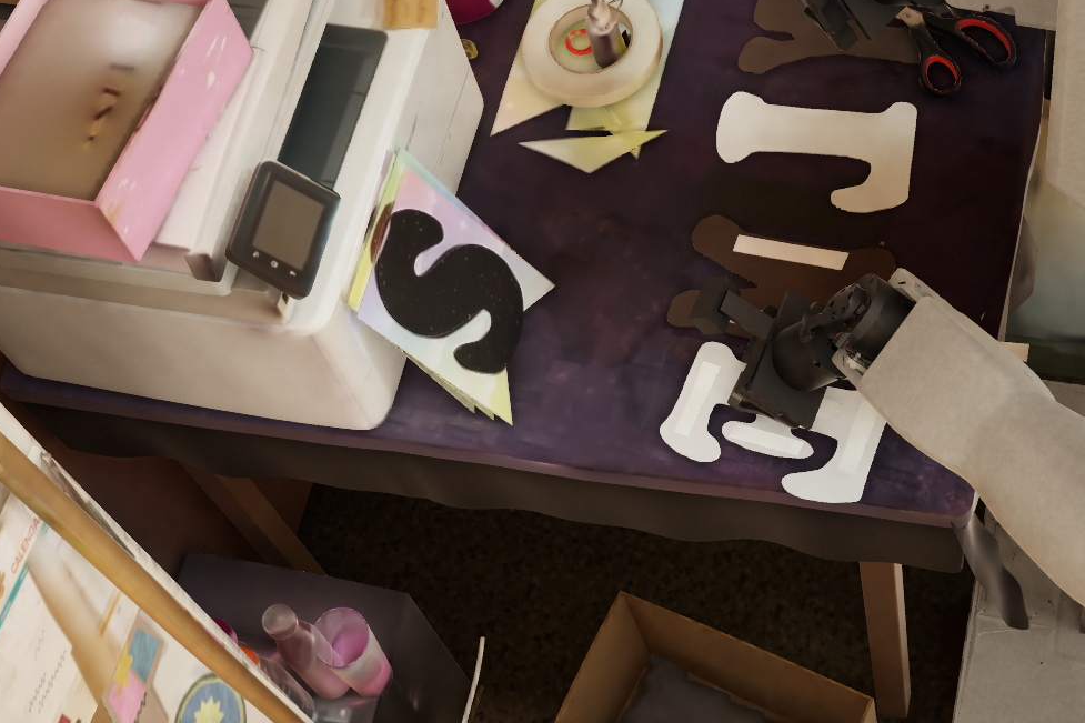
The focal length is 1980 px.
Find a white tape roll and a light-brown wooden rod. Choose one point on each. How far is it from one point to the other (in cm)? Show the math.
White tape roll: at (556, 88), depth ~ 194.3 cm
Light-brown wooden rod: at (164, 609), depth ~ 157.0 cm
Offset across the image ~ 54.7 cm
Depth offset = 194.3 - 157.0 = 37.3 cm
Distance = sqrt(offset across the image**2 + depth offset**2) = sqrt(54.7**2 + 37.3**2) = 66.2 cm
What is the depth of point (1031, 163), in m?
1.847
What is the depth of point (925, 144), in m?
1.873
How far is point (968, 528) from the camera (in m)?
1.755
